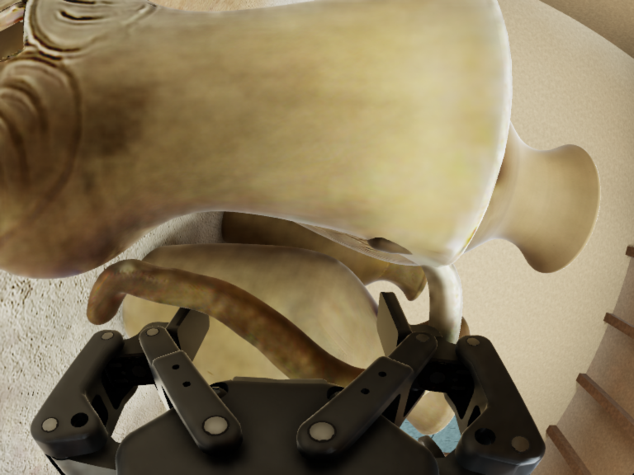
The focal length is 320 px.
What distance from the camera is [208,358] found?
309 mm

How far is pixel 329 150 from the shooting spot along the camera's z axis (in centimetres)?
8.6

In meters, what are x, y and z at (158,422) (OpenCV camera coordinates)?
(-0.043, 0.050, 0.069)

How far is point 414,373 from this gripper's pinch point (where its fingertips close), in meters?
0.09

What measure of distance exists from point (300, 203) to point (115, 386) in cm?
10.4

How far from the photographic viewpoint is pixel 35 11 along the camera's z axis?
6.2 centimetres

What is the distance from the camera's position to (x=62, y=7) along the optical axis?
0.07 metres

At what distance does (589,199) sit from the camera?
29.8cm

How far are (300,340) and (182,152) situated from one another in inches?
3.36

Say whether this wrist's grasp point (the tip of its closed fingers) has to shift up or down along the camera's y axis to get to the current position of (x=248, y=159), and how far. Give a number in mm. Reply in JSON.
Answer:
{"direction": "up", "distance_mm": 56}

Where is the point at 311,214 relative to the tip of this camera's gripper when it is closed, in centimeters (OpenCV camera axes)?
(1.1, -4.0, -5.7)

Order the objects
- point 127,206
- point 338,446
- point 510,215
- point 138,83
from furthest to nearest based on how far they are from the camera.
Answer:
point 510,215 > point 127,206 > point 138,83 > point 338,446

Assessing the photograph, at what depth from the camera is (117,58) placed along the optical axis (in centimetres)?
7.9

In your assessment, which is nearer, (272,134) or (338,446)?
(338,446)

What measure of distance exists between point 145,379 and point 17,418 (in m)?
0.27

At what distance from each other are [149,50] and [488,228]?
350mm

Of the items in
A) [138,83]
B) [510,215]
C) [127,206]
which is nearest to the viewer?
[138,83]

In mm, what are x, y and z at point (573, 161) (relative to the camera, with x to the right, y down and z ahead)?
(345, -103, 325)

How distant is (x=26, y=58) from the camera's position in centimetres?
6.3

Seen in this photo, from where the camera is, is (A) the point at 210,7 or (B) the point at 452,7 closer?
(B) the point at 452,7

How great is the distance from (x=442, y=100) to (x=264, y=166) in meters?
0.05

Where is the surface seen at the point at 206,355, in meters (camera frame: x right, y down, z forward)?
(-0.117, 0.126, 0.310)

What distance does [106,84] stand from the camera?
0.260 ft

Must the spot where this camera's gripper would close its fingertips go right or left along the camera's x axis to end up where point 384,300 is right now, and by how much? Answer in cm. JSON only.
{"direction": "right", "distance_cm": 4.3}

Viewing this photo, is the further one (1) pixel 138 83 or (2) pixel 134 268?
(2) pixel 134 268

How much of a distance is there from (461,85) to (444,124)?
0.01 m

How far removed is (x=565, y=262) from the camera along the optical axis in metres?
0.34
